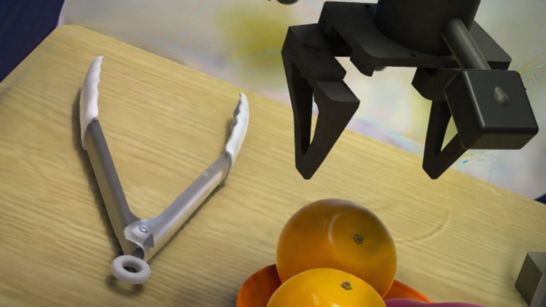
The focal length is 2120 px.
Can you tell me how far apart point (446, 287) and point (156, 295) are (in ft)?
0.699

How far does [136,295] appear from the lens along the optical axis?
129.4 cm

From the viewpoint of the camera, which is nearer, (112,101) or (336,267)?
(336,267)

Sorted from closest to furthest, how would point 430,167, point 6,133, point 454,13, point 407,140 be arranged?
point 454,13 → point 430,167 → point 6,133 → point 407,140

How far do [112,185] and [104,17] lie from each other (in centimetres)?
26.4

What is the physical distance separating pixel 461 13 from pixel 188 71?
0.390 metres

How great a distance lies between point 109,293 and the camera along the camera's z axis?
1.288 m

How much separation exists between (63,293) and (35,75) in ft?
0.887

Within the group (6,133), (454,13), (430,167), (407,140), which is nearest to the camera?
(454,13)

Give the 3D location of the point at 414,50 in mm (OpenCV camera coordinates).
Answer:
(82, -60, 1231)

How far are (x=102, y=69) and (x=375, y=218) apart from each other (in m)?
0.310

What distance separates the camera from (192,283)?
1324 mm

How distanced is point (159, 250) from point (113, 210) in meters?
0.039

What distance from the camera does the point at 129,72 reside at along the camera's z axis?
1.547 meters

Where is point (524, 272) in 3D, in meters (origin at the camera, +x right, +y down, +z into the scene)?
(0.168, 0.080, 1.419)

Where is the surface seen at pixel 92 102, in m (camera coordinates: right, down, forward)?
(-0.122, -0.034, 1.430)

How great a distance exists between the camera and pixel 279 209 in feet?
4.705

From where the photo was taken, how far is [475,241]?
1471 mm

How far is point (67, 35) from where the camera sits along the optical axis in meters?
1.569

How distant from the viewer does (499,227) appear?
149.8 centimetres

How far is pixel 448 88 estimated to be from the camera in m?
1.192

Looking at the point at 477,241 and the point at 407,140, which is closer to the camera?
the point at 477,241

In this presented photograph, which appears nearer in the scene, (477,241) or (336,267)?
(336,267)
